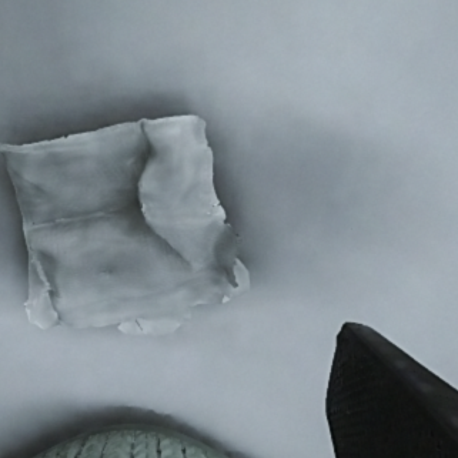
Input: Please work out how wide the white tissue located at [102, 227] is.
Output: 52 mm
